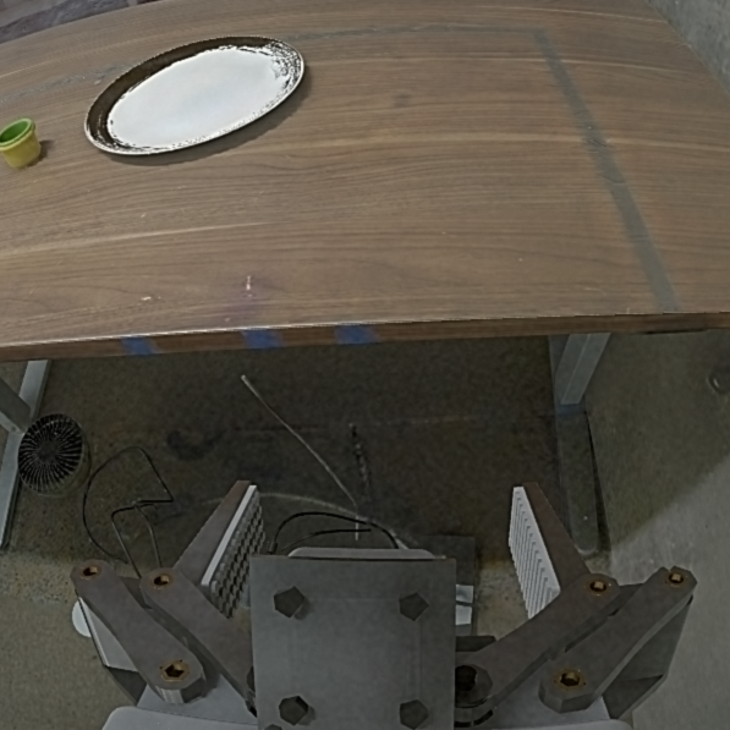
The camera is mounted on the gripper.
Question: Report the spot at (424, 187)'s offset above or below the gripper's aim line in the gripper's own frame. Use cm.
Answer: 10.9 up

Question: Which way and how far, on each of its three axes, should the hand travel to reach the spot at (563, 273)? Use cm.
Answer: 12.5 to the right, 4.5 up, 25.5 forward

Question: how far sideways is the spot at (424, 187) from the tool tip
Use cm.
Answer: 2.2 to the right

Question: Would you say the spot at (262, 297) is less than 20 cm from the gripper's fingertips? Reply YES or NO.
Answer: NO

Question: How far should I advance the hand so its fingertips are level with the spot at (424, 187)? Use cm. Number only.
Answer: 33.2

